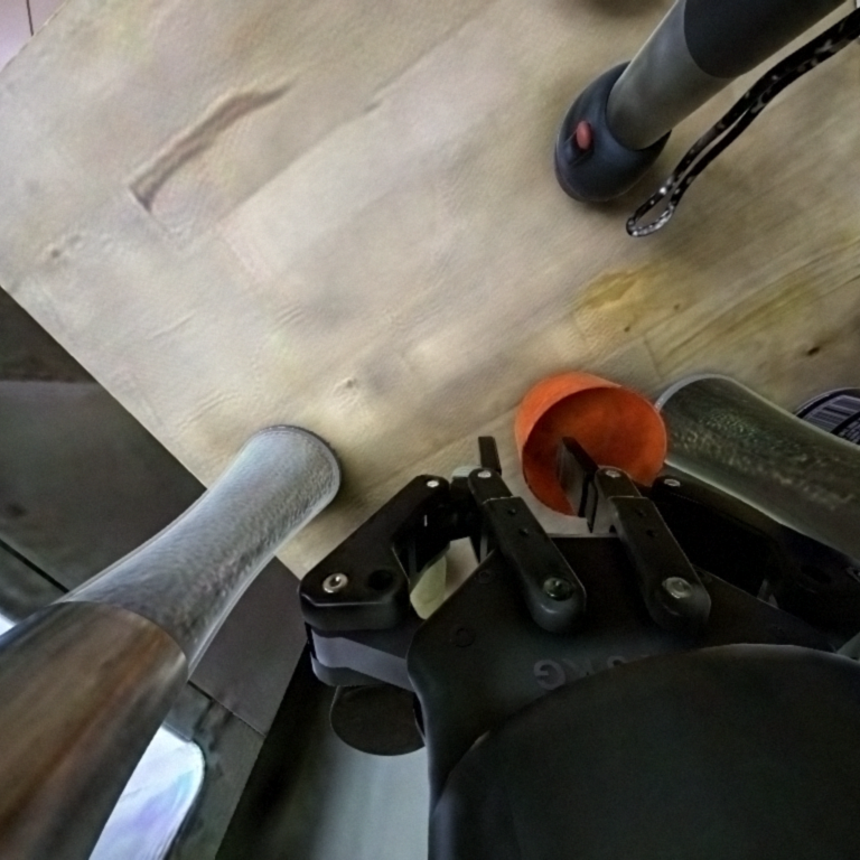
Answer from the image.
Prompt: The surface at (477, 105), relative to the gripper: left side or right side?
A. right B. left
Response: B

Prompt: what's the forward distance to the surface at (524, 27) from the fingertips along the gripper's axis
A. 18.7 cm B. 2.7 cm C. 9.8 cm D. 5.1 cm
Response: D

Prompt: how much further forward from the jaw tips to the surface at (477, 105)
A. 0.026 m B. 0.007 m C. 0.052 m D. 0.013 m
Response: C

